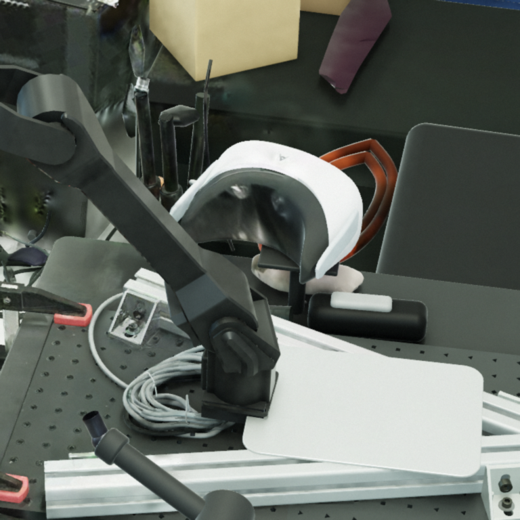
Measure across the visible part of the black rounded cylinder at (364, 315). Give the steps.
Real size: about 12.6 cm
Endpoints: (308, 311), (427, 321)
Apparent size = sqrt((427 - 308)^2 + (321 - 311)^2) = 119 px
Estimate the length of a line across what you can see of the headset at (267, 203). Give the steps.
Real size: about 18.4 cm
Endpoints: (199, 177), (358, 239)
Apparent size = sqrt((358 - 199)^2 + (239 - 177)^2) = 171 px
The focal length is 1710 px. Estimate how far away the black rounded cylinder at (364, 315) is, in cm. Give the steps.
Distance from the camera = focal length * real size / apparent size = 1710 * 12.6 / 119 = 181.1 cm
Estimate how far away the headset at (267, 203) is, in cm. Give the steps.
Distance from the camera = focal length * real size / apparent size = 1710 * 18.4 / 171 = 184.0 cm
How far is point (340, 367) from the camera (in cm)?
170.5
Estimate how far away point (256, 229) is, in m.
1.828
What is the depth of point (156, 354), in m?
1.778
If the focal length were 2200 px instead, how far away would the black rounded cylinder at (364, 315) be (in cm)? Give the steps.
Distance from the camera = focal length * real size / apparent size = 2200 * 12.6 / 119 = 232.9 cm
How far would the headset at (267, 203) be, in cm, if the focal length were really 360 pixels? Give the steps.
Distance from the camera = focal length * real size / apparent size = 360 * 18.4 / 171 = 38.7 cm
